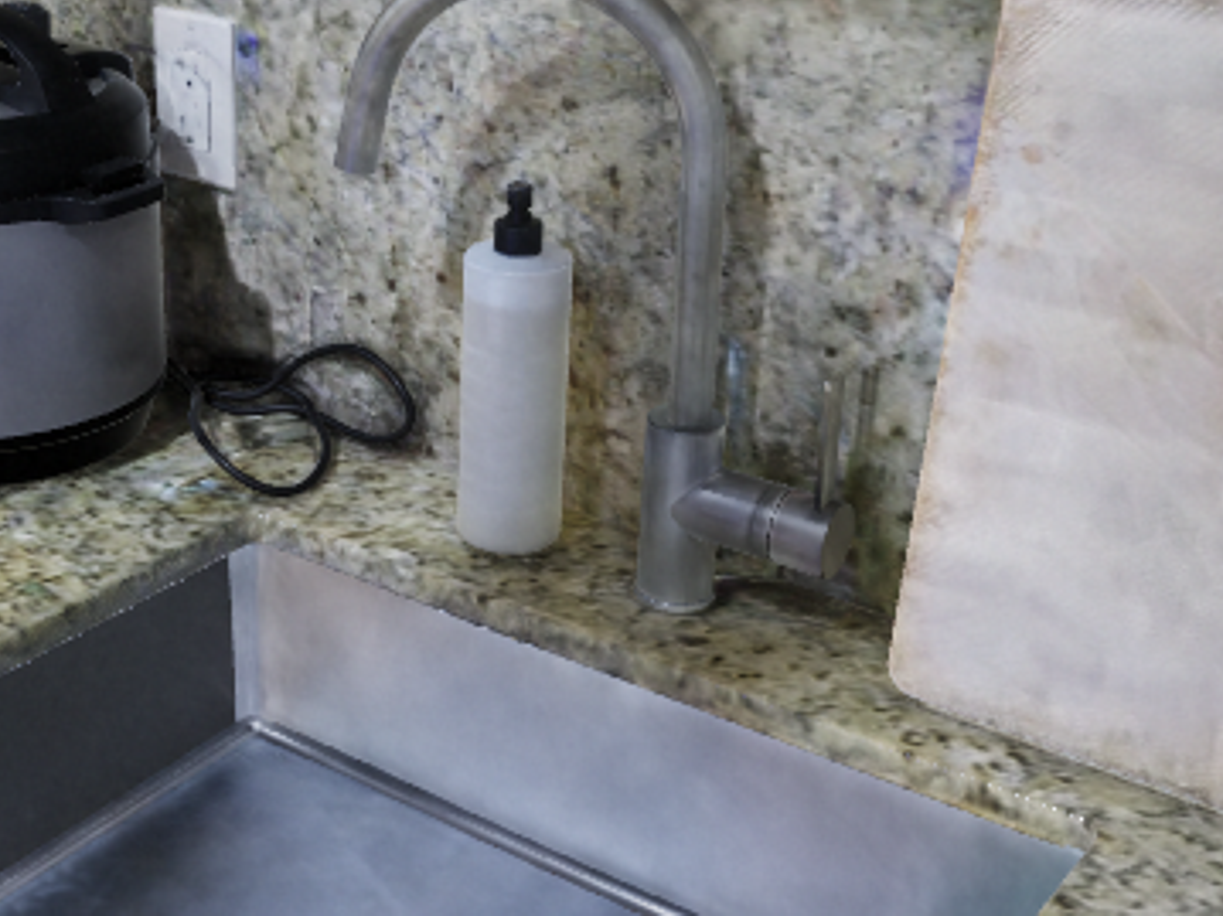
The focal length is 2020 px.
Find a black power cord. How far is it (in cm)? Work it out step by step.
Location: (195, 386)
Edge pixels: (191, 428), (414, 413)
Apparent size = √((414 - 191)² + (428 - 413)²) = 224 px
Actual size ≈ 14.2 cm
Depth = focal length · actual size / apparent size = 2020 · 14.2 / 224 = 128.1 cm
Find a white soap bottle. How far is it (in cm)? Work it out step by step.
Location: (502, 386)
Edge pixels: (460, 395), (564, 399)
Apparent size = √((564 - 460)² + (399 - 395)²) = 104 px
Actual size ≈ 6.0 cm
Depth = focal length · actual size / apparent size = 2020 · 6.0 / 104 = 116.5 cm
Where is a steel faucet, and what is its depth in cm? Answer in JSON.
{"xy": [676, 475], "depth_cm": 109.4}
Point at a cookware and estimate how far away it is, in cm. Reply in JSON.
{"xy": [42, 107], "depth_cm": 119.9}
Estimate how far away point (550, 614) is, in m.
1.121
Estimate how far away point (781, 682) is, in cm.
105.6
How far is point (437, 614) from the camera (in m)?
1.168
